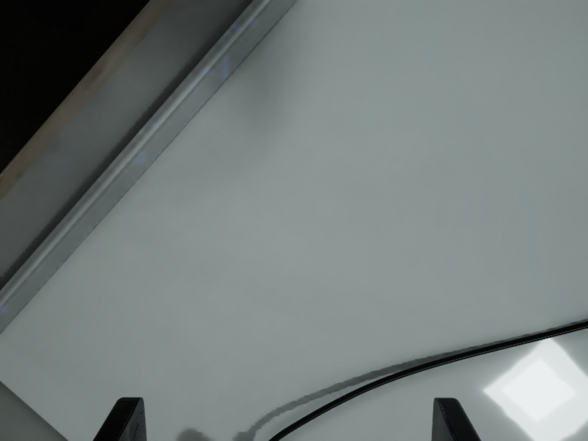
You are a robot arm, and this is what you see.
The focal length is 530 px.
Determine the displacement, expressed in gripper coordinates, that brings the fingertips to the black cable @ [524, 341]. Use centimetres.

Move 13.6 cm right, 3.7 cm down and 13.1 cm forward.

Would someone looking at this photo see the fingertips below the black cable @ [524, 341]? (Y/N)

Y.

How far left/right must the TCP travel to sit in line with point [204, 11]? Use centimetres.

Looks like 4.9 cm left.

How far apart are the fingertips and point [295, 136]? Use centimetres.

That's about 16.7 cm.

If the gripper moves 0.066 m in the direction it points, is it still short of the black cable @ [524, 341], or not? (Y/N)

Y

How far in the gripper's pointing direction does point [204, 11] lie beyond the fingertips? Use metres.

It's 0.162 m.

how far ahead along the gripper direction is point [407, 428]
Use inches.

About 5.5 in, forward only.

